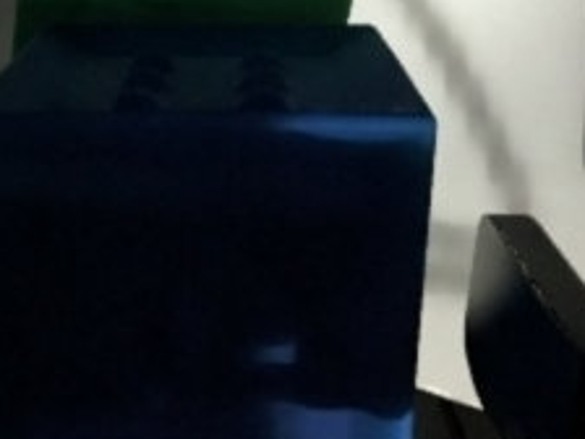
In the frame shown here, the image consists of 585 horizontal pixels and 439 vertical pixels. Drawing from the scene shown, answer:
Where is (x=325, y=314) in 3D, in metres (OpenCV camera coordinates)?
(0.004, 0.012, 0.121)

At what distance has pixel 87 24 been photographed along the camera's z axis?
15.3 centimetres

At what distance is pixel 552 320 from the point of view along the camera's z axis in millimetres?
104

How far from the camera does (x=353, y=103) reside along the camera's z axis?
0.12 metres

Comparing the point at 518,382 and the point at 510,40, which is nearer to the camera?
the point at 518,382

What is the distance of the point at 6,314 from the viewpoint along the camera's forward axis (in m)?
0.12

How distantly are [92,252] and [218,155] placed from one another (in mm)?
20

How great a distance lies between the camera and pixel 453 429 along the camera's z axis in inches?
23.86

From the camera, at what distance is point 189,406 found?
0.407 ft

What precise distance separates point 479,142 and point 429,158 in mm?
179

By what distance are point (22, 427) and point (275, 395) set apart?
0.107 feet

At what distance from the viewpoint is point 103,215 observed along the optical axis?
113 millimetres

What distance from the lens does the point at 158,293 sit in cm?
11.6

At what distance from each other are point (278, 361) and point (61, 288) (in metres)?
0.03

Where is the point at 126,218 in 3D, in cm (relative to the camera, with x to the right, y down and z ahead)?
(-2.0, 0.0, 11.4)
